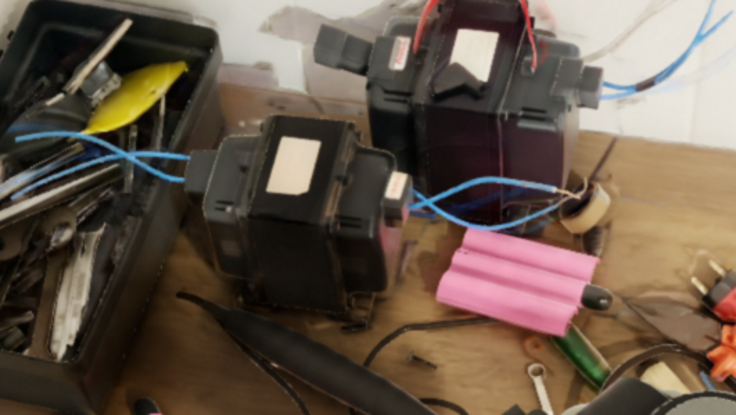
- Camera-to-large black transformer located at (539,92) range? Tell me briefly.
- Around 1171 mm.
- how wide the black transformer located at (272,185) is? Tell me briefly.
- Roughly 163 mm.
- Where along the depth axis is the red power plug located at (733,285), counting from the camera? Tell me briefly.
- Roughly 1196 mm from the viewpoint.
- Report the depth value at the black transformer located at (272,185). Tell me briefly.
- 1162 mm from the camera.
